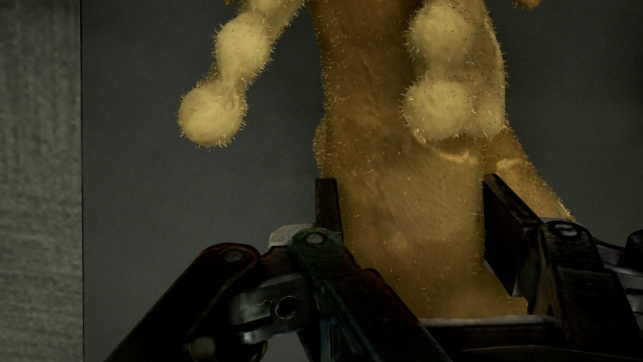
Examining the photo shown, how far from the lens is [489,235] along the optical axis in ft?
0.505

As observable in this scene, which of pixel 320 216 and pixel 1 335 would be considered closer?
pixel 320 216

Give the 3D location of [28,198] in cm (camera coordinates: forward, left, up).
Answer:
(108.1, 59.7, -3.6)

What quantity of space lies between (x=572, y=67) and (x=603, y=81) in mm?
18

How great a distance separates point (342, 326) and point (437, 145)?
0.242 feet

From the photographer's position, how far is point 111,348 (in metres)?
0.323

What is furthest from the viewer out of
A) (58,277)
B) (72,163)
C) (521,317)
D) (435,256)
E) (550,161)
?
(58,277)

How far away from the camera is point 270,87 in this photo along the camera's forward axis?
0.861ft

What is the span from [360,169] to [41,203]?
43.27 inches

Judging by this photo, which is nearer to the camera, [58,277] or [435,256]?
[435,256]

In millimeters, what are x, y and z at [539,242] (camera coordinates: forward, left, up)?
(123, -51, -14)

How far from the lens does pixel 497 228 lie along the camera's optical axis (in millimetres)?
148

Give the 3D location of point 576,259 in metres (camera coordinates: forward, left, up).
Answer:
(0.112, -0.055, -0.017)

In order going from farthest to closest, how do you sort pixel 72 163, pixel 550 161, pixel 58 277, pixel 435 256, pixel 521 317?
pixel 58 277
pixel 72 163
pixel 550 161
pixel 435 256
pixel 521 317

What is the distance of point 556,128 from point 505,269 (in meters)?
0.153

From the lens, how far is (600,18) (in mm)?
249

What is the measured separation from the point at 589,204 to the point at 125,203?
25.2cm

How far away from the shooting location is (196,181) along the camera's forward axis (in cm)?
28.1

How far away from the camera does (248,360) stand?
11.8 centimetres

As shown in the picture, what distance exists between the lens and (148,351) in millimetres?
88

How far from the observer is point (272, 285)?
4.59 inches

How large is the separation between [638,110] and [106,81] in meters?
0.266

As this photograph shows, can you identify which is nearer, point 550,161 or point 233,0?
point 233,0
